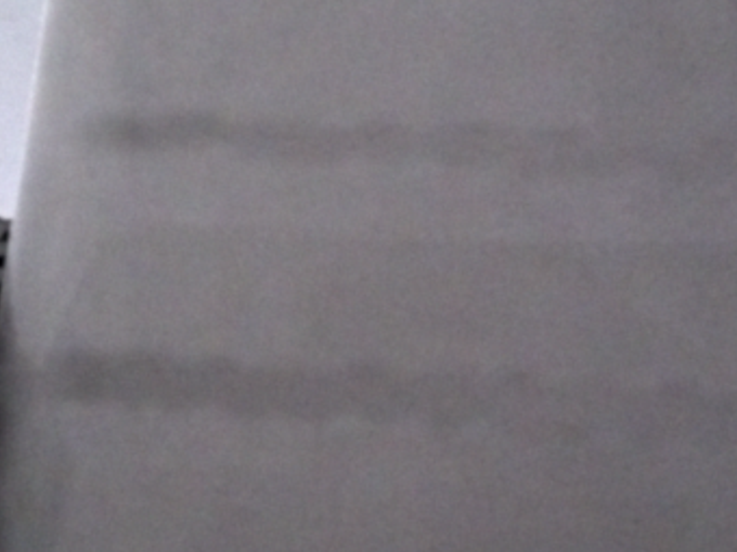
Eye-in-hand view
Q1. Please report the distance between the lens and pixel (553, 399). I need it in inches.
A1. I'd estimate 2 in.

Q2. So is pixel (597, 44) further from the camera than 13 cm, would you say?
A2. No

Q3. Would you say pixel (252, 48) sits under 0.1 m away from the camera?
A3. Yes

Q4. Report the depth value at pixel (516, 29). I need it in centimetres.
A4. 6 cm from the camera.

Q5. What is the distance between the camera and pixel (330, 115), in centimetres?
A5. 6 cm, roughly.

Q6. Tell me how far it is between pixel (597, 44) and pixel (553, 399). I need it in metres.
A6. Approximately 0.02 m.

